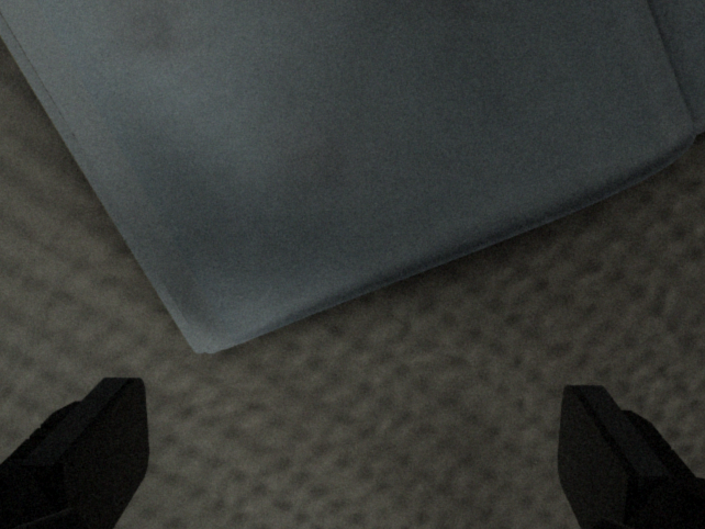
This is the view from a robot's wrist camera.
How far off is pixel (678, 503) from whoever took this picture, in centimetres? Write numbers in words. Ten centimetres
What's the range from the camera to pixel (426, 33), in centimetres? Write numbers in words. Fifteen centimetres
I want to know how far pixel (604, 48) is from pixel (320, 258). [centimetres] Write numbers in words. Eight centimetres
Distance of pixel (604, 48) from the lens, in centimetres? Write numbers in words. Fifteen centimetres
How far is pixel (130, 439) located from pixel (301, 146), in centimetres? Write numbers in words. Eight centimetres
